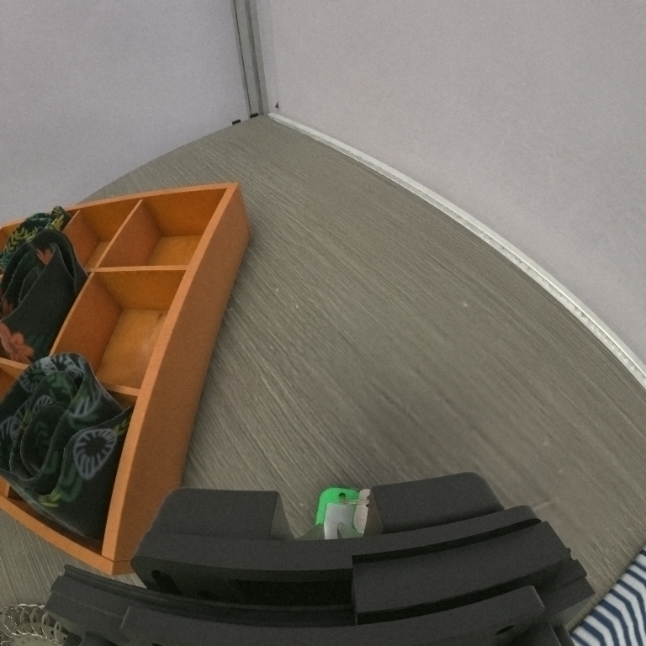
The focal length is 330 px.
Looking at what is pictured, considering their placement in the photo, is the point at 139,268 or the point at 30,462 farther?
the point at 139,268

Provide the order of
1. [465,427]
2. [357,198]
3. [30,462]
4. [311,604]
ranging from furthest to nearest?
1. [357,198]
2. [465,427]
3. [30,462]
4. [311,604]

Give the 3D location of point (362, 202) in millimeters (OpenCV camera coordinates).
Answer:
(37, -112, 289)

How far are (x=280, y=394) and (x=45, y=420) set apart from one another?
13.9cm

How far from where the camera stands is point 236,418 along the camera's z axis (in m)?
0.182

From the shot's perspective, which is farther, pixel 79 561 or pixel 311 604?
pixel 79 561

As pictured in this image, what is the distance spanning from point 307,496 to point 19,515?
159mm

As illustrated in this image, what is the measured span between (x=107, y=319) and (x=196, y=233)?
0.353 feet

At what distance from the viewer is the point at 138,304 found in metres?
0.218

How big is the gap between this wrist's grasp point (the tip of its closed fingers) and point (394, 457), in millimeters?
52

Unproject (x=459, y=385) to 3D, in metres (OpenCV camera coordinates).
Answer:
(0.083, 0.038, 0.186)

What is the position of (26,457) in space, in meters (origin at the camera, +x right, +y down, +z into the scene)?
(-0.148, 0.067, 0.107)

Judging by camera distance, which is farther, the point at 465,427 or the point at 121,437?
the point at 465,427

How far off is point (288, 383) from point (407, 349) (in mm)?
76

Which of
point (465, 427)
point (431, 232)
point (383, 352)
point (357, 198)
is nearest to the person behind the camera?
point (465, 427)

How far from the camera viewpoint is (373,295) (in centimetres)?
22.7

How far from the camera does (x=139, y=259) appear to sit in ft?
0.791

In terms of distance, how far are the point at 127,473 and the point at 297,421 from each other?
96mm

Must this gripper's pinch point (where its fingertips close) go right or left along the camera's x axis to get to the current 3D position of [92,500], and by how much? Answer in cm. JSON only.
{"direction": "left", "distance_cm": 10.0}

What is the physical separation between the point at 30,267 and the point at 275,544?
27.5 centimetres

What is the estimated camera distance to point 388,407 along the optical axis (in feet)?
0.597

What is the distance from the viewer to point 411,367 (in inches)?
7.68

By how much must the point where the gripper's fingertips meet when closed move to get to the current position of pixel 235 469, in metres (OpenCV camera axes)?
(-0.052, -0.019, 0.028)

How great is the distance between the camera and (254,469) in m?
0.165

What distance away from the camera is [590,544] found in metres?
0.118

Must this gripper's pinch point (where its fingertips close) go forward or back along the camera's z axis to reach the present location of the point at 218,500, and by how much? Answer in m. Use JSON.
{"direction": "back", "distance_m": 0.092}

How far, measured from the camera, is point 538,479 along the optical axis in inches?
5.82
